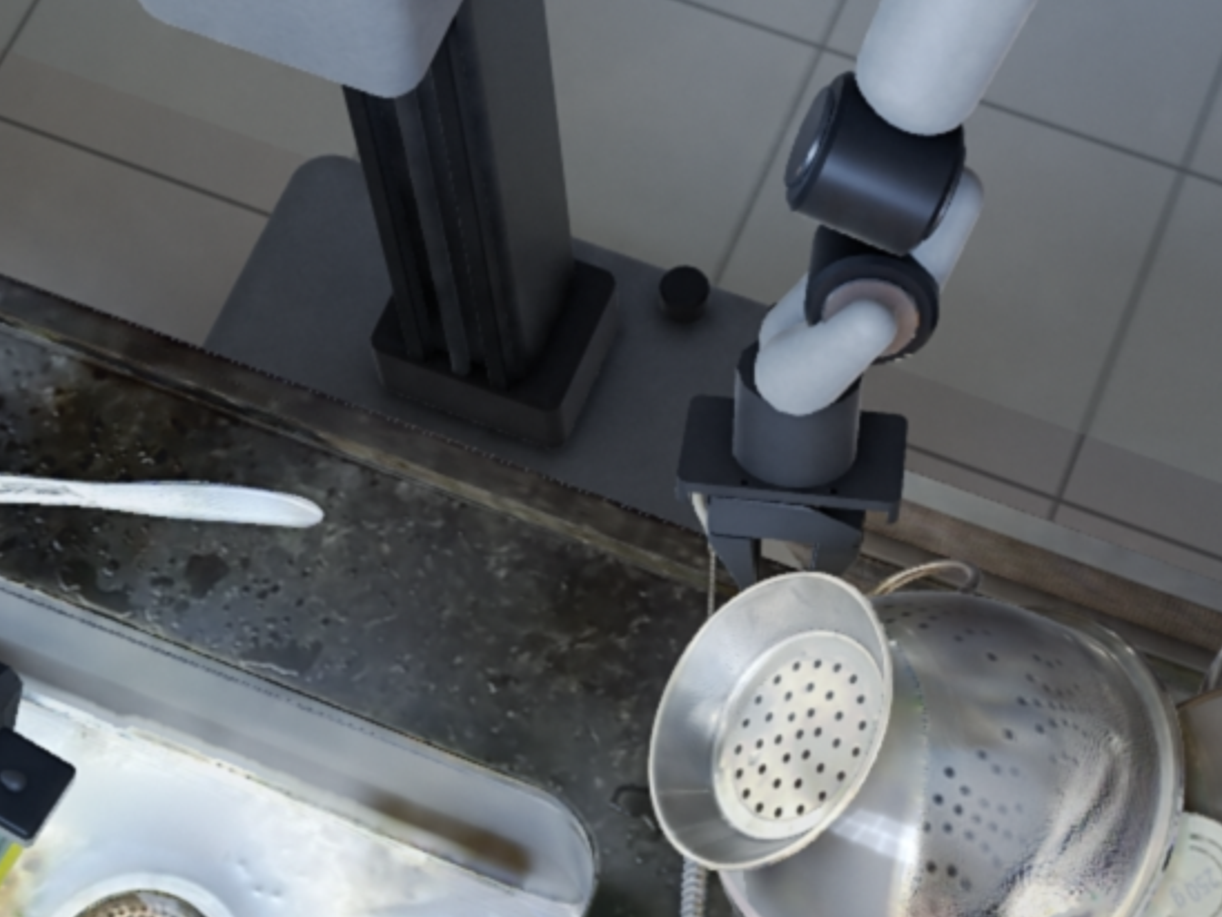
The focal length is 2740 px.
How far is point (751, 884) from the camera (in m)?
1.178
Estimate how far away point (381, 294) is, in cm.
220.6
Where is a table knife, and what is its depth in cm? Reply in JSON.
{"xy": [45, 488], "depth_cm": 139.3}
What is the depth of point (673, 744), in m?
1.206
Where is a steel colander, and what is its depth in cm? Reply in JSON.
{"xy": [895, 742], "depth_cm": 114.3}
